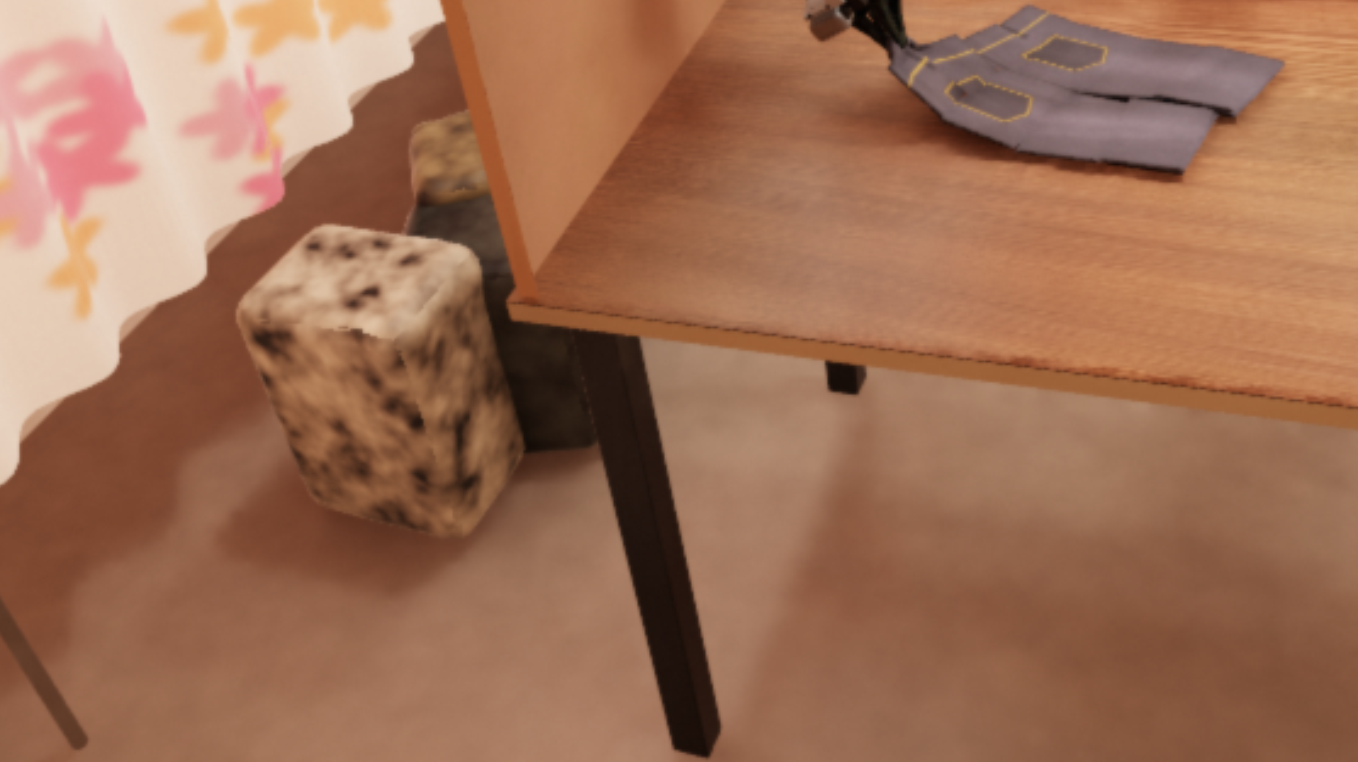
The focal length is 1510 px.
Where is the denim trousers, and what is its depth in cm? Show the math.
Location: (1033, 96)
Edge pixels: (886, 49), (1213, 120)
Span in pixels = sqrt((1213 - 886)^2 + (120 - 49)^2) = 335 px
Actual span: about 34.0 cm
Depth = focal length * actual span / span in pixels = 1510 * 34.0 / 335 = 153.3 cm
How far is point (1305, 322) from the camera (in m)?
1.293
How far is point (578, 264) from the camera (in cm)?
153.3
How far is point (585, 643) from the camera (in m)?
2.094
